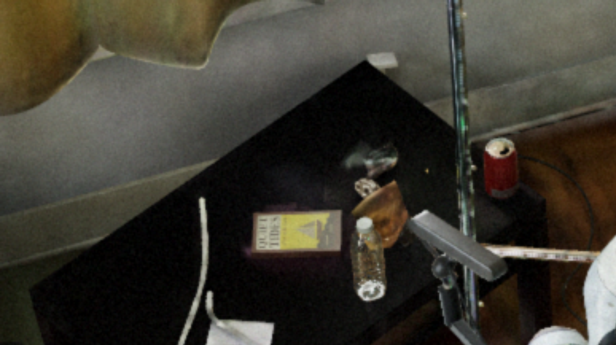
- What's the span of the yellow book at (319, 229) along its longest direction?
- Approx. 0.17 m
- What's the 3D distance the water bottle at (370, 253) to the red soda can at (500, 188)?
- Approx. 0.37 m
